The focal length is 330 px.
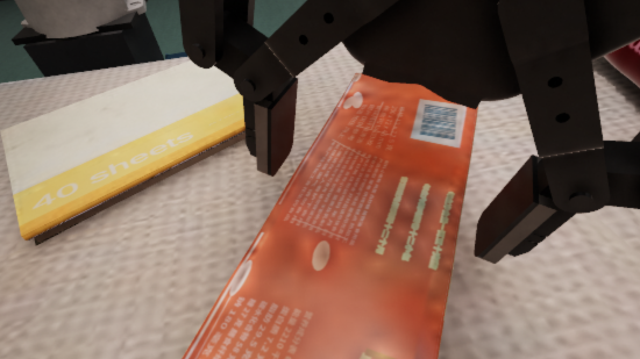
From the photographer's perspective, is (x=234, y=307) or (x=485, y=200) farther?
(x=485, y=200)

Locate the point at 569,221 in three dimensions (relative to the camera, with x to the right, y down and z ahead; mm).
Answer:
(155, 26, 213)

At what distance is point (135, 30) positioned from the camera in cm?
53.5

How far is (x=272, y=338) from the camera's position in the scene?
0.121 m

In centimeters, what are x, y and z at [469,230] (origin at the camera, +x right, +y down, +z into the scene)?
(9.3, 3.2, 21.2)

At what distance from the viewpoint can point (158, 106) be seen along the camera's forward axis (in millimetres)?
305

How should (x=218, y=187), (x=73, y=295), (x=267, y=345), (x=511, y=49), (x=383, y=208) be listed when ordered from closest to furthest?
1. (x=511, y=49)
2. (x=267, y=345)
3. (x=383, y=208)
4. (x=73, y=295)
5. (x=218, y=187)

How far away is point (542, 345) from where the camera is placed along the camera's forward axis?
164mm

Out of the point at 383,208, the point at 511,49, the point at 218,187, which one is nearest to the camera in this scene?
the point at 511,49

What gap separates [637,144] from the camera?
9.4 cm

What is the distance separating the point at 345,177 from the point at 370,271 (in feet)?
0.182

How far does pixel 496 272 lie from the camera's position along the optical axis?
19.1 centimetres

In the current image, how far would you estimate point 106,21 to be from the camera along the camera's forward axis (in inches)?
19.15

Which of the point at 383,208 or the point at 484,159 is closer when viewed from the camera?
the point at 383,208

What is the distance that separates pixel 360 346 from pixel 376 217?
2.29 inches

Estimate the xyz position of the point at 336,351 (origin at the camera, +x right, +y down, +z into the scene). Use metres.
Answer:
(0.006, 0.061, 0.117)

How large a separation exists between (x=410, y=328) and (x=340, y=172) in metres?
0.084

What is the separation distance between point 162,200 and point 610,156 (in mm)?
248

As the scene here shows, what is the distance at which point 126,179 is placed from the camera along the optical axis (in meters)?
0.241

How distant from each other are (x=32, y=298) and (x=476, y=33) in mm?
262

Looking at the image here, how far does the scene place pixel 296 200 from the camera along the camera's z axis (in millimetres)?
167

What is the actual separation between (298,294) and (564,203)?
0.094 metres

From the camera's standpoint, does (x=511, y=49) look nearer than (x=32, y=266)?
Yes
